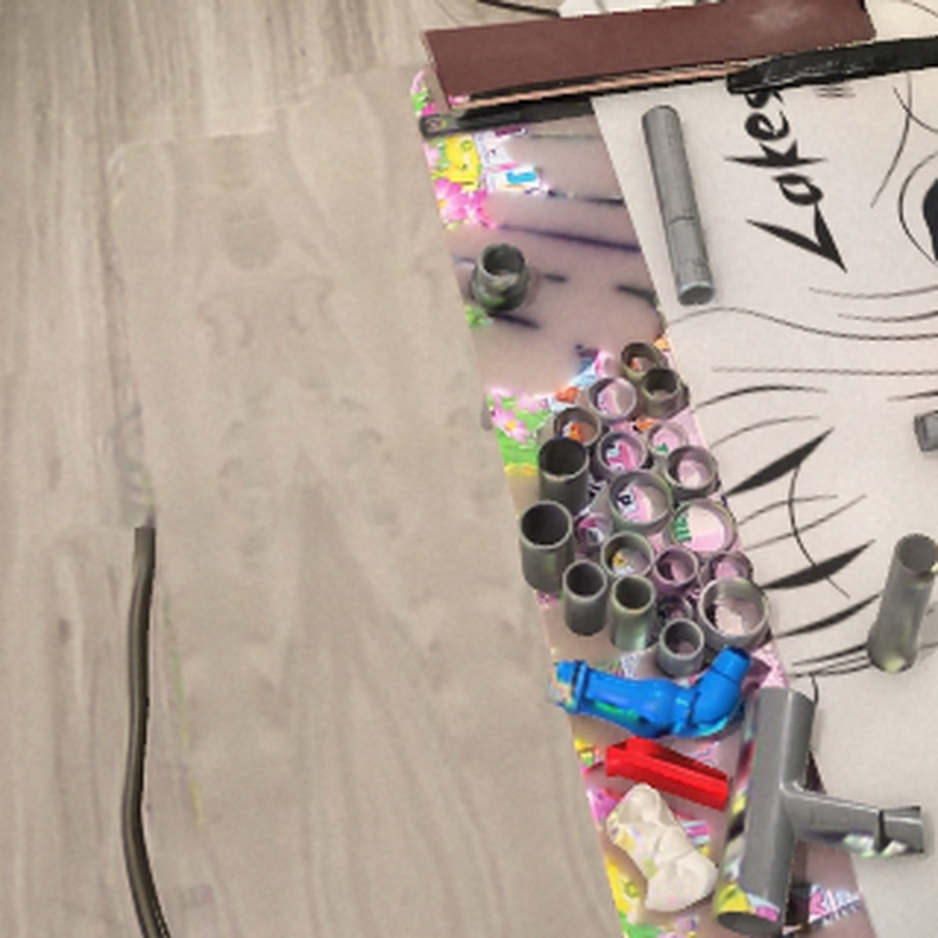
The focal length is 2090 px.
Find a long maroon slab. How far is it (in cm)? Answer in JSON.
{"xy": [526, 54], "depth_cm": 121.0}
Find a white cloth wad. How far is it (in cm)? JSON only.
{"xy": [637, 833], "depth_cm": 95.2}
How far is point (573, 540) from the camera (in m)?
1.010
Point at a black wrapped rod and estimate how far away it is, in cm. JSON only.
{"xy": [913, 54], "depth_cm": 120.5}
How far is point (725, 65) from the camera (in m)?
1.206
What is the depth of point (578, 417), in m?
1.085
